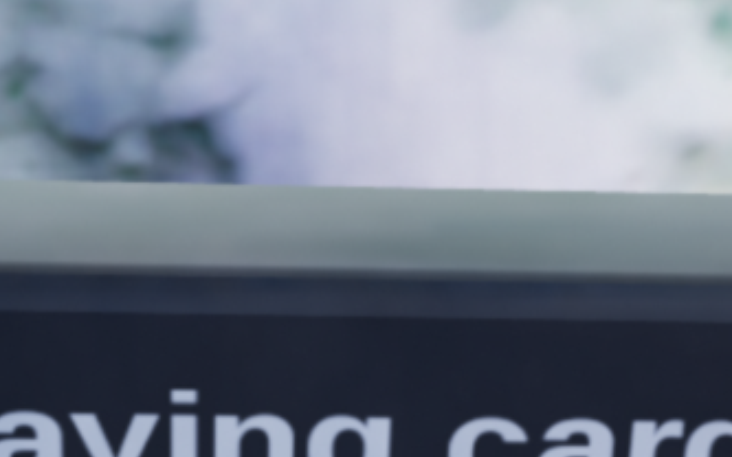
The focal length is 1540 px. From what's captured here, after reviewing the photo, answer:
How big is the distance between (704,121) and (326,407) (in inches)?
3.48

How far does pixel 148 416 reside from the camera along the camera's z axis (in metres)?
0.07

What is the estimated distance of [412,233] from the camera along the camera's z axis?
7.7 cm

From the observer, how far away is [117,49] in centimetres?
14.7

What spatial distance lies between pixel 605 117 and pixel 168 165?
0.141ft

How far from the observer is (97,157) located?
0.15m

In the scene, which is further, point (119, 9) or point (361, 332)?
point (119, 9)

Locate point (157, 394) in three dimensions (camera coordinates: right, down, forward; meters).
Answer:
(-0.010, 0.008, 0.071)

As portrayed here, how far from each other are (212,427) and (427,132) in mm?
82

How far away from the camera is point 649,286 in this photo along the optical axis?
0.236 ft

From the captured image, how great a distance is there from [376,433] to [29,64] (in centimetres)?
8.5

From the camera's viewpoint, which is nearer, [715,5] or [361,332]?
[361,332]

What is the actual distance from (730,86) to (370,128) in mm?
35

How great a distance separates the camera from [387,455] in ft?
0.24

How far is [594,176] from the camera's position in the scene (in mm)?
152

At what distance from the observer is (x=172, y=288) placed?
70mm

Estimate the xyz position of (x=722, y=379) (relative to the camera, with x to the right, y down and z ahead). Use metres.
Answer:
(0.017, 0.007, 0.073)

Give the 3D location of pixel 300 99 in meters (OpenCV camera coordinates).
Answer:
(-0.006, -0.012, 0.149)

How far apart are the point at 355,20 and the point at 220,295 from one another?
8.0 cm

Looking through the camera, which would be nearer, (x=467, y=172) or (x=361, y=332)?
(x=361, y=332)

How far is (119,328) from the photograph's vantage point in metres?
0.07
